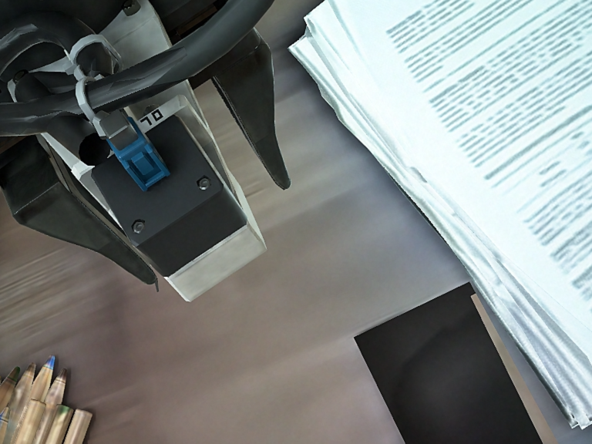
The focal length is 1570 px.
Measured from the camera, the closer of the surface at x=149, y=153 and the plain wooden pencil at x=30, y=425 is the surface at x=149, y=153.
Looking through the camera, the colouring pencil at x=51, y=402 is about 0.886m away.
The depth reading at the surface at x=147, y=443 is 0.875m.
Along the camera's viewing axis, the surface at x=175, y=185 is 0.427m out.
